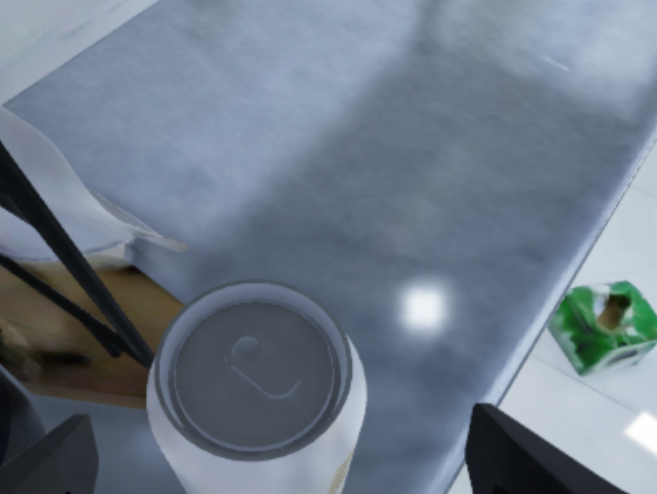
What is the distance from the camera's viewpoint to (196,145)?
14.71 inches

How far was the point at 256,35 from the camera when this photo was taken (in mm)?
451

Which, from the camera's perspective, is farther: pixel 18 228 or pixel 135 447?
pixel 135 447

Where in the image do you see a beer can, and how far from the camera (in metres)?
[288,386], 0.156 metres

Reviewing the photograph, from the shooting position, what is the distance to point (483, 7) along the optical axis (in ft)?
1.576

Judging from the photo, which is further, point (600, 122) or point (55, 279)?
point (600, 122)

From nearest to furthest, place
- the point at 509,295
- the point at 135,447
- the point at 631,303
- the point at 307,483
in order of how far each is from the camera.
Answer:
the point at 307,483
the point at 135,447
the point at 509,295
the point at 631,303

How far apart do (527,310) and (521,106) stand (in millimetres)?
163

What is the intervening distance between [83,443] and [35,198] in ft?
0.185

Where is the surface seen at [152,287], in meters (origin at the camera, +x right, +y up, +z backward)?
(-0.091, -0.021, -0.283)

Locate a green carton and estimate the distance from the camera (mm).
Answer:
(611, 331), 1578 mm

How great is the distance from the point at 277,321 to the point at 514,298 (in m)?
0.183

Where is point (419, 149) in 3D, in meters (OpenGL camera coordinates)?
(0.056, 0.062, -0.380)

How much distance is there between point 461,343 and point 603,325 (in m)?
1.530

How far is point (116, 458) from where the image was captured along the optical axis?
0.247 meters

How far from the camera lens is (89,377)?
25.1cm

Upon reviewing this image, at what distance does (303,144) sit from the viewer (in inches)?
14.90

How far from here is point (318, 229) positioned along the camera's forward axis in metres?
0.335

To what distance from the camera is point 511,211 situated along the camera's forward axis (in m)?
0.351
